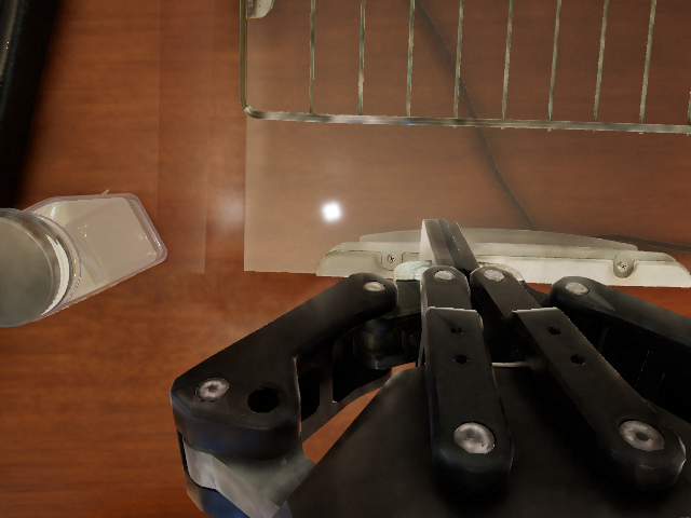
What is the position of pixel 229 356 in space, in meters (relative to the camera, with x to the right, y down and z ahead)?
(-0.022, 0.019, 0.098)

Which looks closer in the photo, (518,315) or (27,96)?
(518,315)

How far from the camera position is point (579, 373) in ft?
0.291

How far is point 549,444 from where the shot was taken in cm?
8.3

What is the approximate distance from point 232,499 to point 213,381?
0.020m

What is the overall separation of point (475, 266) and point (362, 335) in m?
0.037

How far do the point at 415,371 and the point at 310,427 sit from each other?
0.097 feet

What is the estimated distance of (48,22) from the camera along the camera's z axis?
269 millimetres

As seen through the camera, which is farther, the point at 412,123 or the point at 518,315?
the point at 412,123

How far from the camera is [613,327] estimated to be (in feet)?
0.376

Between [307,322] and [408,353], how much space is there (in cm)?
3.2

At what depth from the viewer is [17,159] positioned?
0.915 feet

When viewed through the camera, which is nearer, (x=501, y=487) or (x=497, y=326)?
(x=501, y=487)

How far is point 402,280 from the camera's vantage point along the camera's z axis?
0.136 m

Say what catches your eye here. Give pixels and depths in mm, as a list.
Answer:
- silver jar lid (27, 260): 183 mm

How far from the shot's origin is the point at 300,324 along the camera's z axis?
0.353ft

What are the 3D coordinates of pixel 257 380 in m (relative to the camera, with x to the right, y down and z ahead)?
(-0.016, 0.022, 0.092)

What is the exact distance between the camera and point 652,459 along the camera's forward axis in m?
0.072
